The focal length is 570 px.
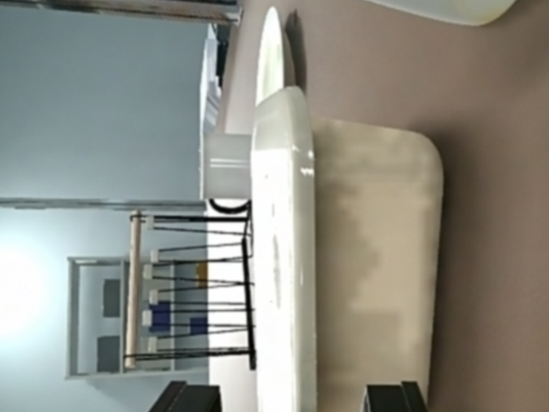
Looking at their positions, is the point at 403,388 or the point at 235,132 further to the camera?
the point at 235,132

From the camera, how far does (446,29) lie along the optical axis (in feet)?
0.807

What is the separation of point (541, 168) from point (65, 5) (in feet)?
3.355

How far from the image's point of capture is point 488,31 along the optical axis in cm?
21.0

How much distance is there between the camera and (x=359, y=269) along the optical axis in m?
0.229

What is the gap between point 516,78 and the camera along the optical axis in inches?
7.54

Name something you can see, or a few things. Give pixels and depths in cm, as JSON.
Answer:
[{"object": "white mug", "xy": [229, 182], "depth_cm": 74.4}, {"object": "white plate", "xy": [283, 71], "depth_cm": 53.0}, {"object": "black cup rack", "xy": [134, 253], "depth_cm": 85.2}]

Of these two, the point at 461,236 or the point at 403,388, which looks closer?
the point at 403,388

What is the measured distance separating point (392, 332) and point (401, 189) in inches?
2.39

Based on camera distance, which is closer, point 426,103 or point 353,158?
point 353,158

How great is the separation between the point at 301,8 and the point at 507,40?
38.2cm

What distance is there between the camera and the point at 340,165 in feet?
0.735

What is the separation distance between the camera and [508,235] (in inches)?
7.57

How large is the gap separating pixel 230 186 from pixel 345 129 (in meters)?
0.521

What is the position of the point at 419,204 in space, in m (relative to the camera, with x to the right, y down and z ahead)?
(0.060, -0.001, 0.233)

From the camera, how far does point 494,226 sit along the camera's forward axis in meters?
0.202

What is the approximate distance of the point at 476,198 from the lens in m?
0.215

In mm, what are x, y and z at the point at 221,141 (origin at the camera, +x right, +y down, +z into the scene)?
(-66, -81, 748)
